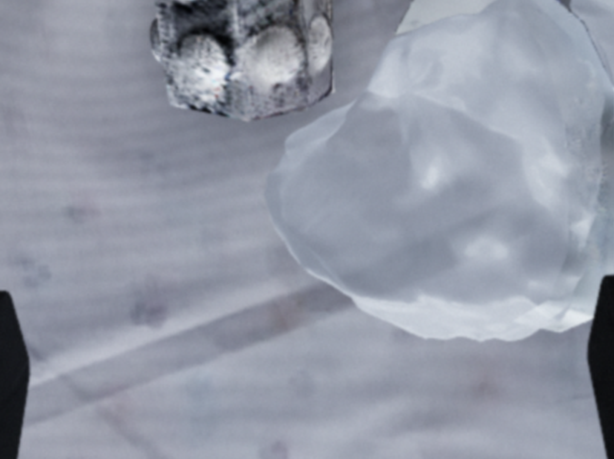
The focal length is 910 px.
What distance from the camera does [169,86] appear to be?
0.173m

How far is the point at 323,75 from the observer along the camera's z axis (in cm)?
18.1

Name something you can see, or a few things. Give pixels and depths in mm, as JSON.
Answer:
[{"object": "crumpled translucent wrapper", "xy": [383, 214], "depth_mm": 190}]

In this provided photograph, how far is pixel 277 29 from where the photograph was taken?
0.164m

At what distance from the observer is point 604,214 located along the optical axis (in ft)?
0.570

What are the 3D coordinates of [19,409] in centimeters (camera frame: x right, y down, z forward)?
(-3.7, 2.3, 11.7)

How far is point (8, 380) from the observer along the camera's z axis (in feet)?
0.373

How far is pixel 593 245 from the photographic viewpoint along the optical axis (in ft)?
0.587

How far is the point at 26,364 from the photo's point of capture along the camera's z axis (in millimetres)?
121

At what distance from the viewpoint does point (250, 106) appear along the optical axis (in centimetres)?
16.8
